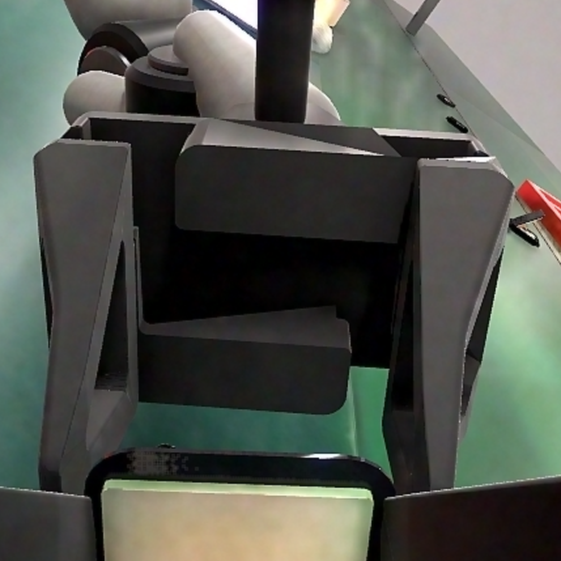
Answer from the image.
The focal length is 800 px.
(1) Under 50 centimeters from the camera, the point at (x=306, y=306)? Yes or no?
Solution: yes
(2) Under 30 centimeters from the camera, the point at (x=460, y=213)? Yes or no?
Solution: yes
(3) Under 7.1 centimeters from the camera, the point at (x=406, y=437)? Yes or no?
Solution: no
